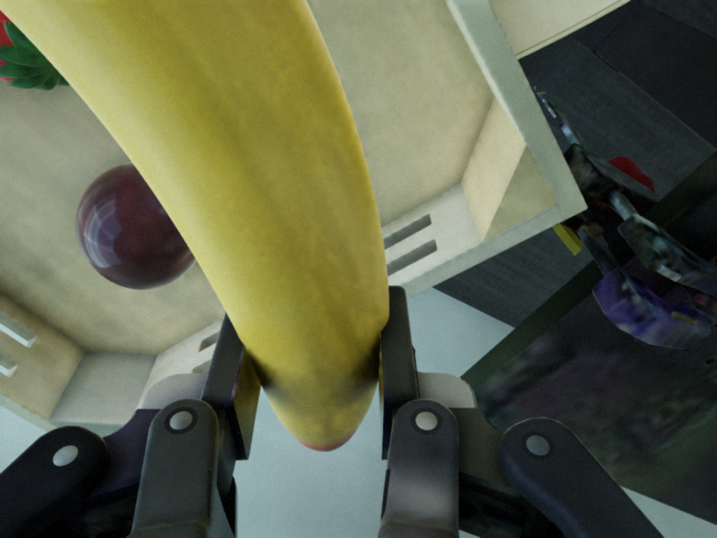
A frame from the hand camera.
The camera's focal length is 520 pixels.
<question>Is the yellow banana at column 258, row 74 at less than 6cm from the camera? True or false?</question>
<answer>False.</answer>
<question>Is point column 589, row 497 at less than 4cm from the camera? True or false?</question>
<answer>False.</answer>
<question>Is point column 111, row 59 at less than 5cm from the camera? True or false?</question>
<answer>False.</answer>
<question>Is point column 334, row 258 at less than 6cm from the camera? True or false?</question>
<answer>False.</answer>
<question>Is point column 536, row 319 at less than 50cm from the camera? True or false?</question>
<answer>True.</answer>
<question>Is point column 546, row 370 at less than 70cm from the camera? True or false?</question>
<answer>True.</answer>
